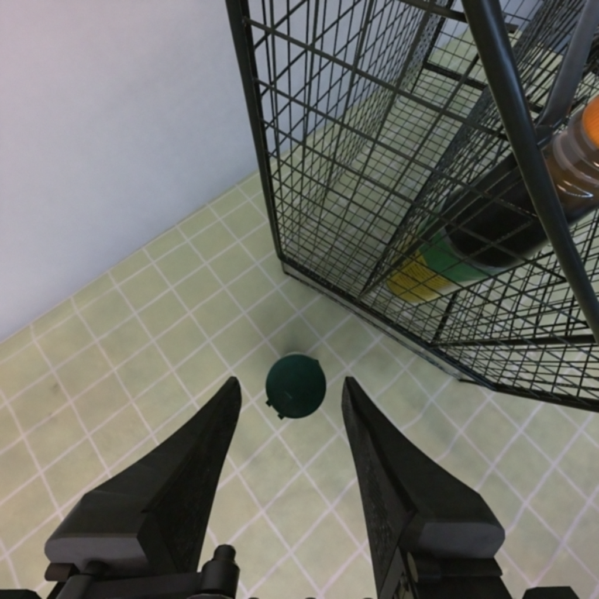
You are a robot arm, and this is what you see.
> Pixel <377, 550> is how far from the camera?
6.8cm or so.
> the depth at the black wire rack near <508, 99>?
Approximately 4.0cm.
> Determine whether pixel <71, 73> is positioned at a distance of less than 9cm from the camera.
No.
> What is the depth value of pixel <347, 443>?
Close to 19.8cm.
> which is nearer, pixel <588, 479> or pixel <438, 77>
Pixel <588, 479> is in front.
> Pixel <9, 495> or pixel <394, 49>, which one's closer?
Going with pixel <9, 495>.
